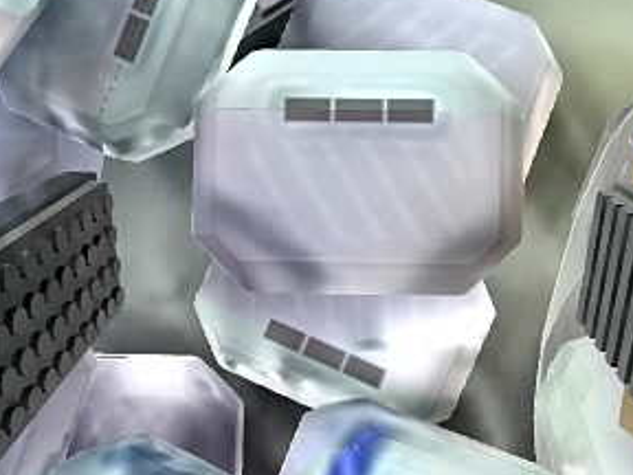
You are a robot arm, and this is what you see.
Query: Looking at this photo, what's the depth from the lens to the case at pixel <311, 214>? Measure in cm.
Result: 10.3 centimetres
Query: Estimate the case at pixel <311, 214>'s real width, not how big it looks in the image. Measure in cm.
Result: 5.7 centimetres
